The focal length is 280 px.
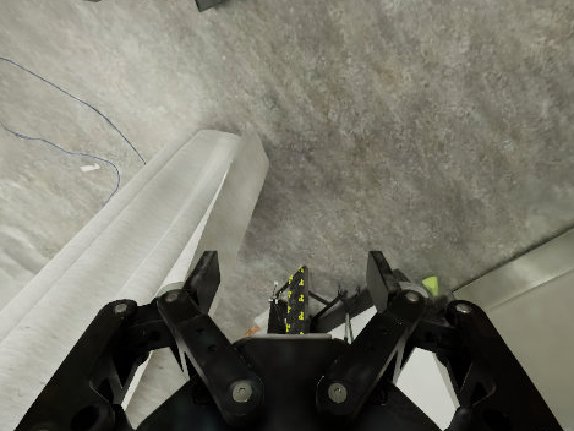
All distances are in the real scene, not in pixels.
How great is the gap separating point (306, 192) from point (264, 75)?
0.58 meters

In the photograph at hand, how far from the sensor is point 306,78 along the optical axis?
121.4cm

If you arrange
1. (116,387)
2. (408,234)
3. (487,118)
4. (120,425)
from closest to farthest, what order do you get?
1. (120,425)
2. (116,387)
3. (487,118)
4. (408,234)

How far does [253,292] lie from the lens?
6.107 ft

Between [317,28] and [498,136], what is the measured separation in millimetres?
945

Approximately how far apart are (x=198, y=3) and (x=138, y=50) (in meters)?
0.35

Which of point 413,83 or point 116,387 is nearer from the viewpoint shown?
point 116,387

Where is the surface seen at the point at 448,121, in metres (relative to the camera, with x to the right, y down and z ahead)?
(0.732, -0.422, 1.259)

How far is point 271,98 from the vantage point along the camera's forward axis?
4.141 feet

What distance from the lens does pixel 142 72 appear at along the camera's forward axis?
1247 mm

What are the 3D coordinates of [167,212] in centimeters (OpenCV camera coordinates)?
(-33.3, -0.8, 79.9)

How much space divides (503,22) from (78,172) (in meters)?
2.03

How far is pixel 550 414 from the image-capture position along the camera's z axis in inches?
2.83

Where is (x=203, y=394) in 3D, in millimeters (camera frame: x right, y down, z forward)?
(-25, 54, 85)

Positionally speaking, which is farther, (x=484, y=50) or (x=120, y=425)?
(x=484, y=50)

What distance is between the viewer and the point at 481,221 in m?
1.50

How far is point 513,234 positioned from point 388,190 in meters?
0.77

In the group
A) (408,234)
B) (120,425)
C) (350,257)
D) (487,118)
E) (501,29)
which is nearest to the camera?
(120,425)

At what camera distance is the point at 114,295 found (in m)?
0.56

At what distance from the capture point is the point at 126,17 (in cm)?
115.0

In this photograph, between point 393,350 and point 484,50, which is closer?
point 393,350

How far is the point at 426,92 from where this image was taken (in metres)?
1.21

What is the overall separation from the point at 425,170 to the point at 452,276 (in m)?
0.75
